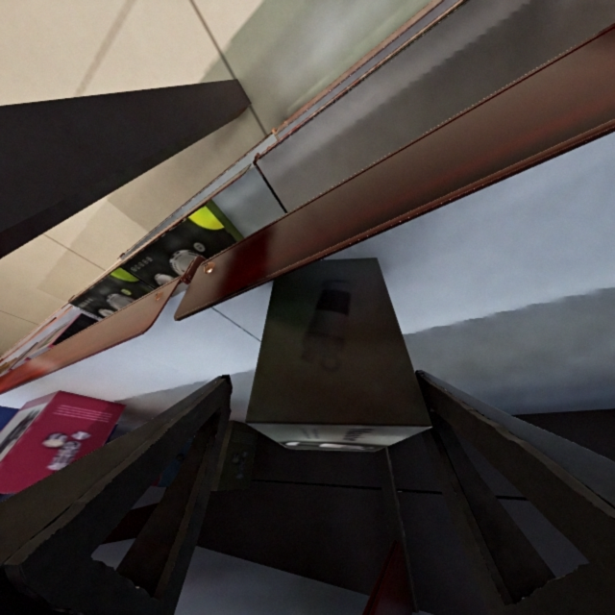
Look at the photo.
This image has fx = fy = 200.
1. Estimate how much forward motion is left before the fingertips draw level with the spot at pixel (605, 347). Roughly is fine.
Around 0.11 m to go.
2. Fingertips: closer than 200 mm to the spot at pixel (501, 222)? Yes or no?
yes
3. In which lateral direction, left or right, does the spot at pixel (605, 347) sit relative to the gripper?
My answer: right.
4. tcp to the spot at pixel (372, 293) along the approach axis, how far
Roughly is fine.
Roughly 0.04 m.
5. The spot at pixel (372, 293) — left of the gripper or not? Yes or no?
no
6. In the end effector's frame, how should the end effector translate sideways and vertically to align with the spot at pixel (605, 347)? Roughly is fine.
You'd move 0.32 m to the right and 0.06 m down.
